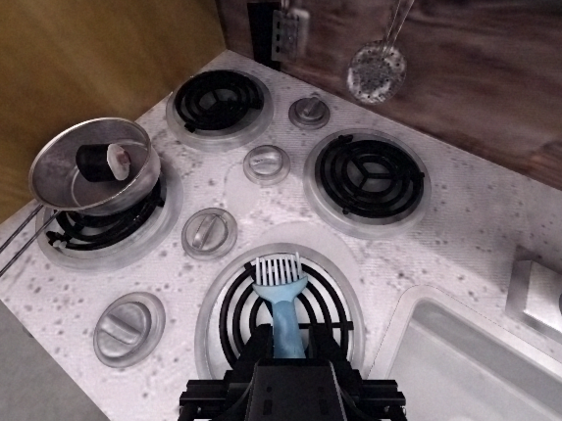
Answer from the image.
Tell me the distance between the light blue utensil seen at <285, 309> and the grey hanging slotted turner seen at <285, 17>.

roughly 26.0 cm

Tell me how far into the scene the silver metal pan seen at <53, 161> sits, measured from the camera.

roughly 19.7 cm

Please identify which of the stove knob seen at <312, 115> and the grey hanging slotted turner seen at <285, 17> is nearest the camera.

the grey hanging slotted turner

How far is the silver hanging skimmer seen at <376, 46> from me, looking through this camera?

roughly 16.4 cm

